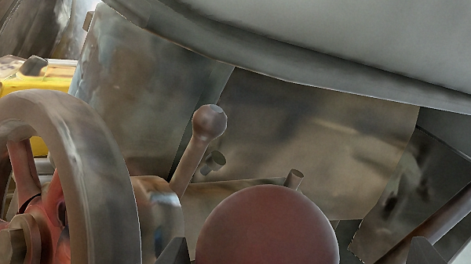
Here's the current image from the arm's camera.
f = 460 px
Query: Approach-axis distance from fingertips to the spot at pixel (x=467, y=207), please. Give it in millimetres.
Result: ~125mm
Query: In this wrist-cam shot, is the spot at pixel (x=467, y=207) right of the fingers?
Result: yes
Query: Left or right: which way must the jaws travel to line up with the spot at pixel (x=104, y=29)?
Result: left
Query: In gripper-forward terms, how far away is the spot at pixel (x=104, y=29) from the tips in millimetres?
Result: ~170mm
